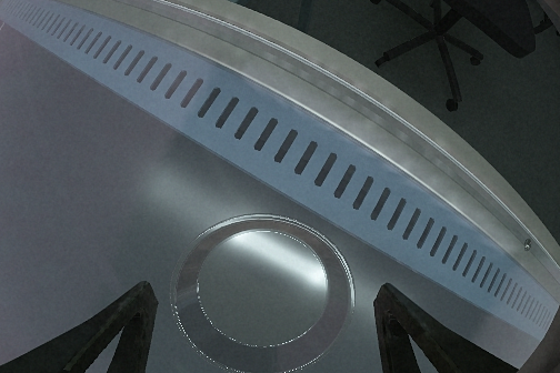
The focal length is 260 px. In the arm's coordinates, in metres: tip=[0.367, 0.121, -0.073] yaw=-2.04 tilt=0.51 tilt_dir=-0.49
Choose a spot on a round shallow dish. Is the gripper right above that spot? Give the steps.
Round shallow dish: at (232, 309)
Spot straight below the gripper: (265, 290)
Gap right in the picture: about -0.015 m
Gap up in the picture: about -0.011 m
Picture right, in the arm's axes = (cos(yaw), sin(yaw)) = (cos(-2.04), sin(-2.04)) = (-0.452, -0.892)
Picture up, in the arm's axes = (-sin(yaw), cos(yaw)) = (0.892, -0.452)
Move = gap right * picture right + gap up * picture up = -0.015 * (-0.452, -0.892) + (-0.011) * (0.892, -0.452) = (-0.003, 0.018) m
Target = tip + move = (0.367, 0.121) + (-0.003, 0.018) = (0.364, 0.139) m
Length of the move = sqrt((-0.003)^2 + 0.018^2) = 0.018 m
Lined up (within 0.02 m)? 0.018 < 0.02, so yes
